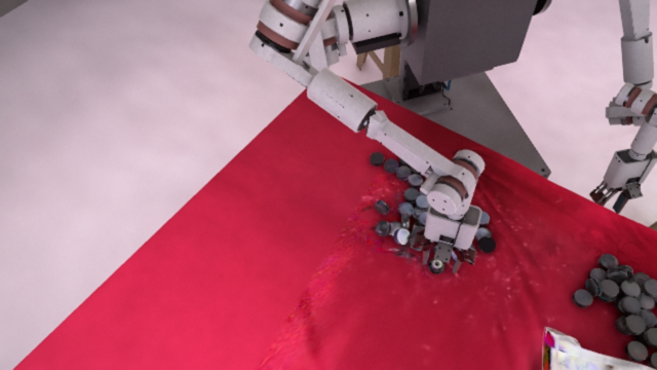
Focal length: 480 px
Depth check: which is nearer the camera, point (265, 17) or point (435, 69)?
Point (265, 17).
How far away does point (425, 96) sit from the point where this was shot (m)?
1.635 metres.
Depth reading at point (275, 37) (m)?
0.699 metres.
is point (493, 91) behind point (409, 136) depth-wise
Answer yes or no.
Yes.
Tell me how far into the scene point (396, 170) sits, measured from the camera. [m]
1.108 metres.
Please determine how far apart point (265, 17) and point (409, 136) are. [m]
0.269 metres.
